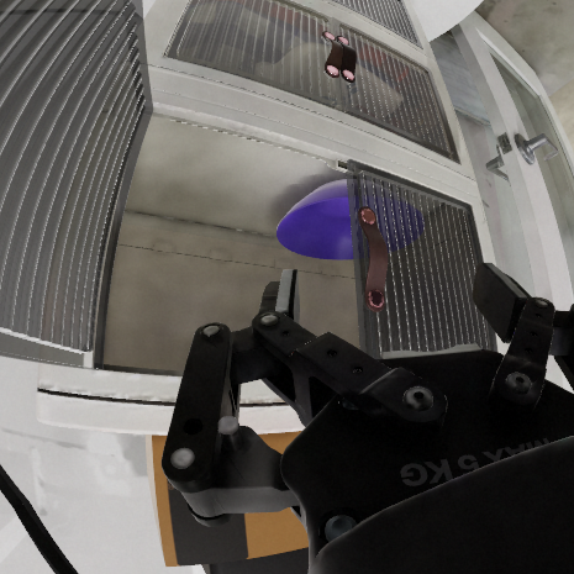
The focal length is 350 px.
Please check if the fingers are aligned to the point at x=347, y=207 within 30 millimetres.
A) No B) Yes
A) No
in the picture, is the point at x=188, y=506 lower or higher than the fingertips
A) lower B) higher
A) lower
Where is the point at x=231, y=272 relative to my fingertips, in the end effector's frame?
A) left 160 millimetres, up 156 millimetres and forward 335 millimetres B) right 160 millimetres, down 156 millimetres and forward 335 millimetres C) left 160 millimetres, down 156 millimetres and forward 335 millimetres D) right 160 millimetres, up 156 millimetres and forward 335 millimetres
C) left 160 millimetres, down 156 millimetres and forward 335 millimetres
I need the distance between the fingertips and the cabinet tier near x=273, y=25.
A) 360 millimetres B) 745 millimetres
A) 360 millimetres
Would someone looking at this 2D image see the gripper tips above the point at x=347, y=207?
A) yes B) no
B) no
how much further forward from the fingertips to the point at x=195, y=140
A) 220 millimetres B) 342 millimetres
A) 220 millimetres
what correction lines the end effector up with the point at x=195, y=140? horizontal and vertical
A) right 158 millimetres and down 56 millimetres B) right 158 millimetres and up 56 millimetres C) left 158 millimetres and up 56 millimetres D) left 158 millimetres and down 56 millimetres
C) left 158 millimetres and up 56 millimetres
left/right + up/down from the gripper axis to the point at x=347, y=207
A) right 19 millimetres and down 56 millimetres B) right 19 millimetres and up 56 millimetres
A) right 19 millimetres and down 56 millimetres
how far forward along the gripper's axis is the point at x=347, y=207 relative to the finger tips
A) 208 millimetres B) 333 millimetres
B) 333 millimetres
